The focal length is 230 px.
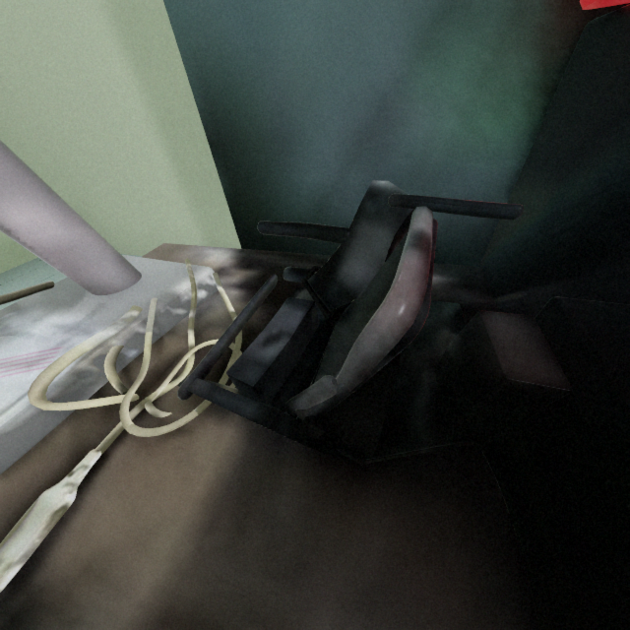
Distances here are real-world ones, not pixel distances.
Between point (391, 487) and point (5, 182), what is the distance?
0.907ft

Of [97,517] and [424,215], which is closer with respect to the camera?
[424,215]

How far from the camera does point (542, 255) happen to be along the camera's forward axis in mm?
148

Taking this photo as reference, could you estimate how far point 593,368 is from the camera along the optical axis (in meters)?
0.074

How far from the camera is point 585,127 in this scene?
0.129 meters

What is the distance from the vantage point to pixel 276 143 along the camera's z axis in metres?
0.245

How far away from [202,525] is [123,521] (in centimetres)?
4.0

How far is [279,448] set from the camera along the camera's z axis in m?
0.130

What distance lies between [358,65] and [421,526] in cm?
31.0

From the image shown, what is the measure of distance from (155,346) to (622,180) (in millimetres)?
301

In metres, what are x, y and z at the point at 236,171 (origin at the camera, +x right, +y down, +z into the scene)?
(-0.094, -0.171, 0.277)

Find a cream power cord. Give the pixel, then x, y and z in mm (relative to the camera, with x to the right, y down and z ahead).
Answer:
(29, 528), at (-128, 95, 104)

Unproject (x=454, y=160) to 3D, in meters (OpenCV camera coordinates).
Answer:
(0.127, -0.140, 0.211)

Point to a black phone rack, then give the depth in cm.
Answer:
(483, 357), 9.8 cm

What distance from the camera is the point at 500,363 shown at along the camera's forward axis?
8.7 cm

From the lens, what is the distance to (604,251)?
0.347ft

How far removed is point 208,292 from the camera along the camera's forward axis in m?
0.239

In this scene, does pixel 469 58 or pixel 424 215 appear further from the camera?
pixel 469 58

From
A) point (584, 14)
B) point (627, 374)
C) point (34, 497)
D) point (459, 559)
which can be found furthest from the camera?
point (584, 14)
